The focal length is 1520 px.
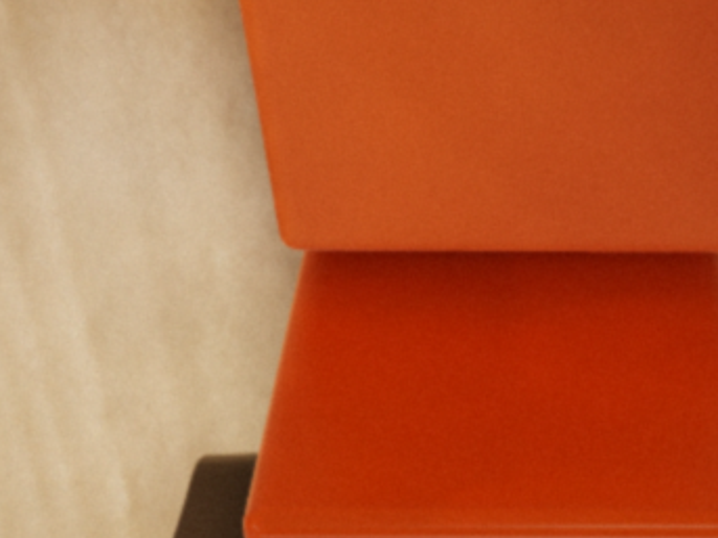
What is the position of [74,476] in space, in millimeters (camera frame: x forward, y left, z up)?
(127, 23, -17)

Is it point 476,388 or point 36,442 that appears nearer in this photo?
point 476,388

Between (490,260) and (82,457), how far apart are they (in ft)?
0.15

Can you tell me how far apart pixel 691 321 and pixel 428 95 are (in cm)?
2.1

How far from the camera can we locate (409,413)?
83 millimetres

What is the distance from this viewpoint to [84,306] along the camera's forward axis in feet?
0.39

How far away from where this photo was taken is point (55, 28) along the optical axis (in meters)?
0.10

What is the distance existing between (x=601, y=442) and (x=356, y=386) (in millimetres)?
14

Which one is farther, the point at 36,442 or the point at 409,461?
the point at 36,442

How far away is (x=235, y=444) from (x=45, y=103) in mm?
32

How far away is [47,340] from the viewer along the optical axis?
0.391 feet

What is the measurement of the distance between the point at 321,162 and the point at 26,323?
0.132ft

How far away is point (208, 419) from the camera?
12.2cm

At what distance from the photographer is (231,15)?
0.338ft

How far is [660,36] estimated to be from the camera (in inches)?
3.14

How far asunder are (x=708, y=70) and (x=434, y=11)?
0.01 metres

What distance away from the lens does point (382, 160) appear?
0.284 feet

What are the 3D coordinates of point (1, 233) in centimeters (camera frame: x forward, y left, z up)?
(11.4, 2.6, 0.3)

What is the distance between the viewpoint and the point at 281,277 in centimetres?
11.4

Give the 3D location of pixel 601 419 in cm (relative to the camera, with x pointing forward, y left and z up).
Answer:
(8.1, -1.3, -0.8)
